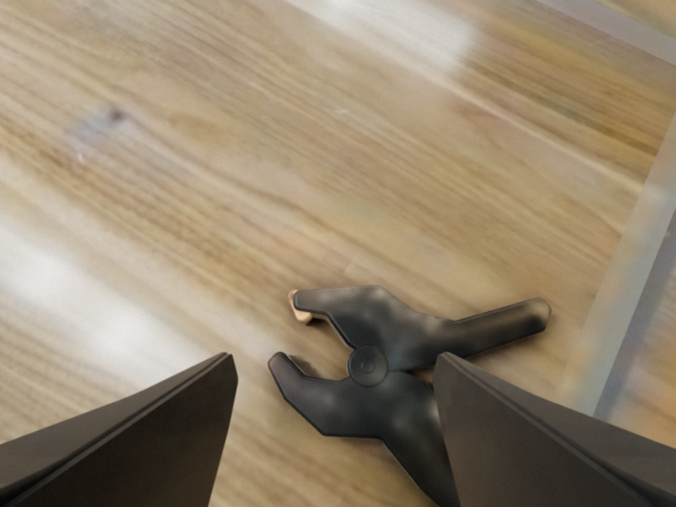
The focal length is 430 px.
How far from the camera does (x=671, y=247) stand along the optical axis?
0.211 metres

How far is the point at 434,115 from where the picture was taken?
0.760 feet

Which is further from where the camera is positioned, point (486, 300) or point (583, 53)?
point (583, 53)

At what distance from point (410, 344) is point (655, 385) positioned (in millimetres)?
114

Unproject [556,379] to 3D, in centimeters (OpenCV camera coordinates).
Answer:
(9.7, 5.6, 19.2)

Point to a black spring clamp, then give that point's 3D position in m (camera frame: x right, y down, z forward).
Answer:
(383, 390), at (0.018, 0.055, 0.174)

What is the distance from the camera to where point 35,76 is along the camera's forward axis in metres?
0.236

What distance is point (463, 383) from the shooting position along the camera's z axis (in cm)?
8.6

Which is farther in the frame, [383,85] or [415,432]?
[383,85]

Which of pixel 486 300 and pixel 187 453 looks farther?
pixel 486 300

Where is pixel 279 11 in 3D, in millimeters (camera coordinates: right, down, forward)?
(-34, -141, 251)

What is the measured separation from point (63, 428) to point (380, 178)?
185 millimetres

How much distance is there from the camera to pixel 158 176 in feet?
0.720

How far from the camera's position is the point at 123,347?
0.194m

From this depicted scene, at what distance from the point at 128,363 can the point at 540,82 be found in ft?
0.837

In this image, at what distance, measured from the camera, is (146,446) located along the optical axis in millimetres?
62

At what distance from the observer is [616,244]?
211 mm

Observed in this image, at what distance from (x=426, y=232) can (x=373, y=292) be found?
0.157ft
